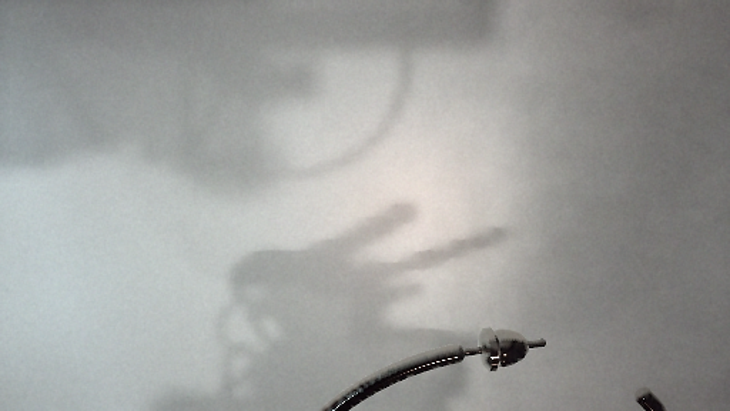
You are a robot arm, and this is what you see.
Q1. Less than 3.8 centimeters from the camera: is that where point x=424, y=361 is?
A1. No.

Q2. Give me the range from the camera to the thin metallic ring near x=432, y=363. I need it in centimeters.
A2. Roughly 9.1 centimeters.

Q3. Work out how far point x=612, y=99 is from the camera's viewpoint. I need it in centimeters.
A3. Estimated at 20.8 centimeters.

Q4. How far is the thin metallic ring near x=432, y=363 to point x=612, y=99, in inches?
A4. The distance is about 5.3 inches.

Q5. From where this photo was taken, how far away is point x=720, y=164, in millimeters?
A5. That's 223 millimeters.

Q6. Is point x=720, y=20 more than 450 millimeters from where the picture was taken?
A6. No.

